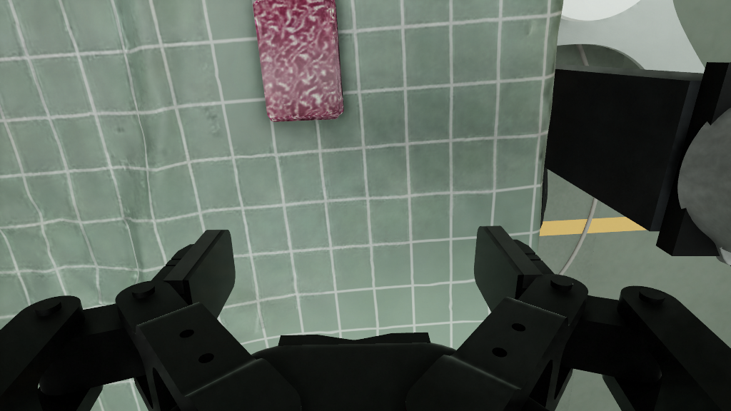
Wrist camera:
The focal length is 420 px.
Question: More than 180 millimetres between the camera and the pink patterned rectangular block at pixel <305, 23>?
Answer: Yes

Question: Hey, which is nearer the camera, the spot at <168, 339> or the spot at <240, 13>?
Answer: The spot at <168, 339>

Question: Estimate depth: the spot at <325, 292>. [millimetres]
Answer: 415 millimetres

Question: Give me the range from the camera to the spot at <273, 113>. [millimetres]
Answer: 339 millimetres

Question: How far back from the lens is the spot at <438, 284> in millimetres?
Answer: 416 millimetres

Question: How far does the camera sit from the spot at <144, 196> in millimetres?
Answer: 368 millimetres

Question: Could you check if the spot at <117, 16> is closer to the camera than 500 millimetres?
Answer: Yes

